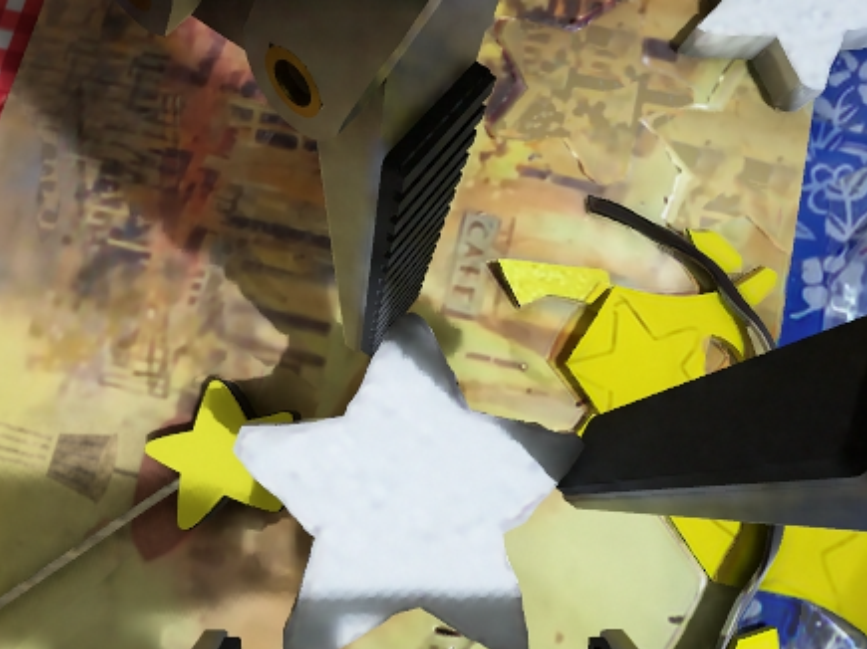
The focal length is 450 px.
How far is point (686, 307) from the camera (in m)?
0.167
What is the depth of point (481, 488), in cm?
9.9
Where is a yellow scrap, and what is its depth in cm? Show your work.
Pixel: (708, 243)
Edge pixels: (694, 229), (741, 269)
Size in pixels = sqrt((741 - 694)**2 + (269 - 229)**2) = 62 px
Real size ~ 2.3 cm
Distance from the camera = focal length * real size / size in pixels = 450 * 2.3 / 62 = 16.7 cm
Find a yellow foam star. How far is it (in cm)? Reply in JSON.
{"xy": [218, 486], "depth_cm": 15.2}
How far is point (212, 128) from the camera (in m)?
0.183
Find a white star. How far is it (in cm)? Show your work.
Pixel: (415, 540)
Edge pixels: (406, 611), (409, 312)
Size in pixels = sqrt((409 - 406)**2 + (611 - 312)**2) = 299 px
Real size ~ 6.5 cm
Distance from the camera = focal length * real size / size in pixels = 450 * 6.5 / 299 = 9.8 cm
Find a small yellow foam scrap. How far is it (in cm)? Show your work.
Pixel: (577, 287)
Edge pixels: (506, 281), (603, 291)
Size in pixels = sqrt((603 - 506)**2 + (291 - 281)**2) = 98 px
Real size ~ 3.7 cm
Distance from the camera = focal length * real size / size in pixels = 450 * 3.7 / 98 = 17.0 cm
